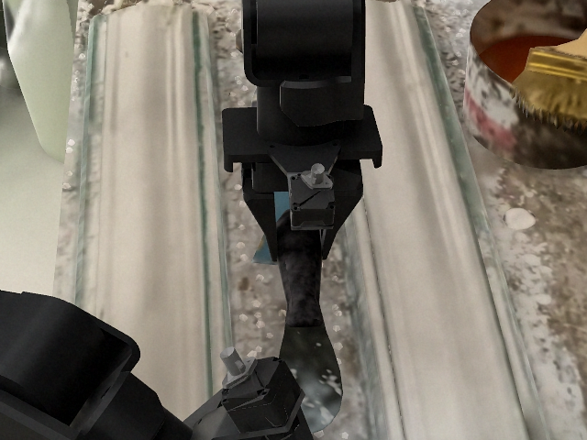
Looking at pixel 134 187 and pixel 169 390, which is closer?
pixel 169 390

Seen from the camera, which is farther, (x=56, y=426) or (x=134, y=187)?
(x=134, y=187)

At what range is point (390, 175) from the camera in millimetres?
945

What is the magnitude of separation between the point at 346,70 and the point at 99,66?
1.258ft

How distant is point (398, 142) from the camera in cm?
97.3

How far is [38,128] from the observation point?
2150 mm

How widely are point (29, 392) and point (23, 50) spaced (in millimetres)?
1560

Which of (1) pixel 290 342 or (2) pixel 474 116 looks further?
(2) pixel 474 116

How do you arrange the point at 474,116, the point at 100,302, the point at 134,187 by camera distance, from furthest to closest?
the point at 474,116 > the point at 134,187 > the point at 100,302

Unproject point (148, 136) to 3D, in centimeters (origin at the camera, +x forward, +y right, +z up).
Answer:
(97.1, -12.2, 7.0)

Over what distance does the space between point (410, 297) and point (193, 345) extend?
0.535 ft

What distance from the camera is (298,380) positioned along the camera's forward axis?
74.0cm

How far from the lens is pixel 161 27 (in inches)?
42.77

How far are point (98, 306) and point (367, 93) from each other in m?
0.33

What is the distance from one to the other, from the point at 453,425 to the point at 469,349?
7.0 centimetres

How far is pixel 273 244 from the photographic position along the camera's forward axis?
0.79 meters

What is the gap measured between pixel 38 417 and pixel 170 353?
287 millimetres

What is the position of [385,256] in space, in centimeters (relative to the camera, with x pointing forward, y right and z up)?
(88.1, 7.0, -2.7)

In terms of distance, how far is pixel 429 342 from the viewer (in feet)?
2.69

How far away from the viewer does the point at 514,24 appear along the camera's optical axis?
104.5cm

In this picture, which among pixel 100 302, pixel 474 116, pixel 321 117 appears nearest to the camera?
pixel 321 117

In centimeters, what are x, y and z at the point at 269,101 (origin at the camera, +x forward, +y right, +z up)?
(72.9, -1.5, 7.5)

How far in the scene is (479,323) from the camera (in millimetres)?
834
